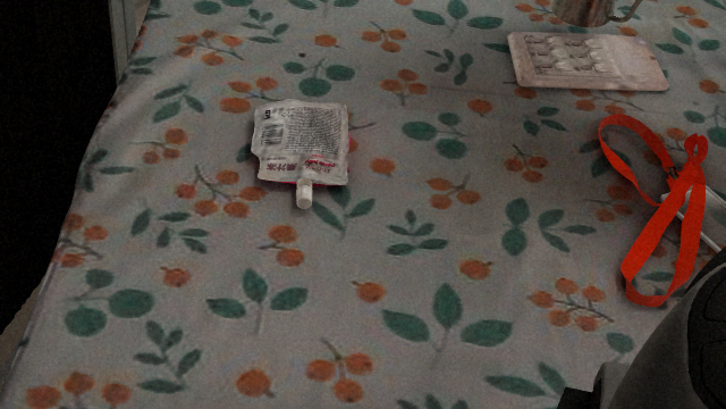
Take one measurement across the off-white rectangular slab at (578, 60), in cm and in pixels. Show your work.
Real span ≈ 16.8 cm
Endpoints: (511, 58), (657, 64)
Span in pixels = sqrt((657 - 511)^2 + (64 - 58)^2) = 146 px
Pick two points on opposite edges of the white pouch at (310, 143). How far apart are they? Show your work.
Real span ≈ 9.4 cm
Endpoints: (252, 142), (349, 145)
Span in pixels = sqrt((349 - 252)^2 + (145 - 142)^2) = 97 px
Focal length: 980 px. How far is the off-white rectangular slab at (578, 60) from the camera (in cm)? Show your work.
Depth = focal length * real span / span in pixels = 980 * 16.8 / 146 = 112.8 cm
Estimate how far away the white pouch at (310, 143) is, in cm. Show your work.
Depth = focal length * real span / span in pixels = 980 * 9.4 / 97 = 95.0 cm
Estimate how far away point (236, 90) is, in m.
1.031
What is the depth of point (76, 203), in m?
0.880
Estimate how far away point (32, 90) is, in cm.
131.4
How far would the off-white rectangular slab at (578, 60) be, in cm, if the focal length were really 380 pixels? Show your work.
Depth = focal length * real span / span in pixels = 380 * 16.8 / 146 = 43.7 cm
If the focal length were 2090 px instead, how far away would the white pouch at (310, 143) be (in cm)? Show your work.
Depth = focal length * real span / span in pixels = 2090 * 9.4 / 97 = 202.5 cm
